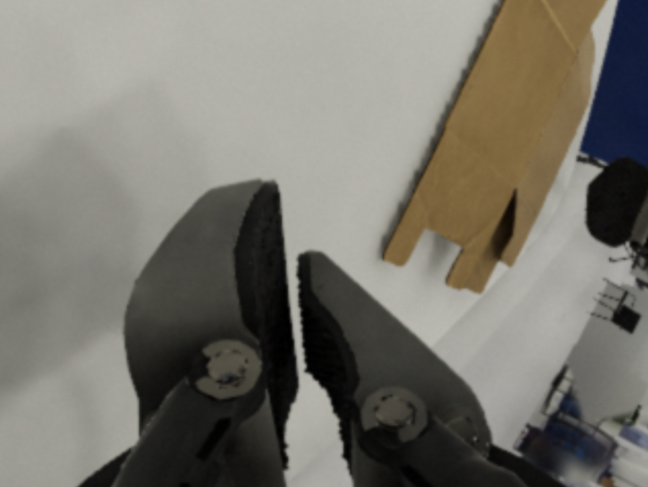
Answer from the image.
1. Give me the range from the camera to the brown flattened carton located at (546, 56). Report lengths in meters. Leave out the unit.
0.268
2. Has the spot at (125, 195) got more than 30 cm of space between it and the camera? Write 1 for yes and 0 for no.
0
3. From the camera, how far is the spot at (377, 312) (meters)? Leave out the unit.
0.103
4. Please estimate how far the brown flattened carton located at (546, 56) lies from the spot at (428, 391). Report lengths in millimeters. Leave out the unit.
229
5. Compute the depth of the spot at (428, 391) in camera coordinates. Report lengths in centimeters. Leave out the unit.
9.1
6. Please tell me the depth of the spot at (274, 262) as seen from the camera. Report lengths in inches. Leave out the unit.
4.0
